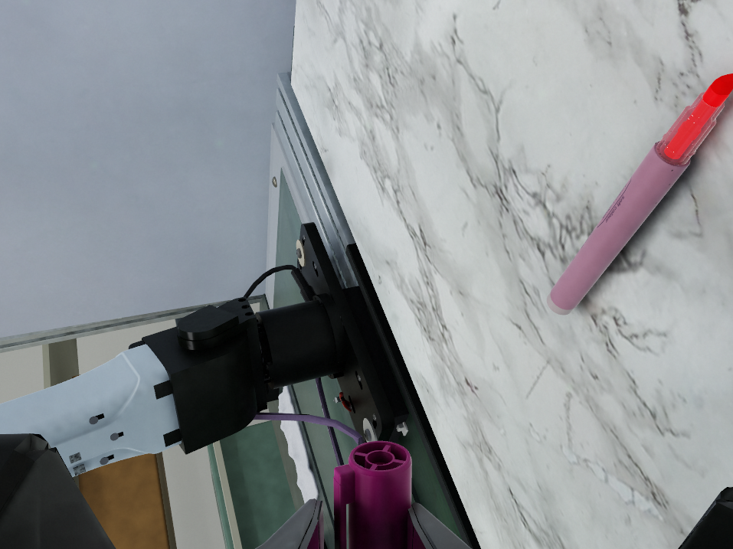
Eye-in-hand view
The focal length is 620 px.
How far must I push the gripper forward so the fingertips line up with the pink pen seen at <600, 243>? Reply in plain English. The along-axis distance from the fingertips to the pink pen seen at <600, 243> works out to 3.6 inches.
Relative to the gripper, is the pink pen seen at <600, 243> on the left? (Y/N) N.
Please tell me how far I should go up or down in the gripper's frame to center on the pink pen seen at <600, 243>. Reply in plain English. The up/down offset of the pink pen seen at <600, 243> from the tool axis, in the end effector's frame, is 0.4 inches up.
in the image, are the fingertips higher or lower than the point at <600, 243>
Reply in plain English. The fingertips are lower in the image.
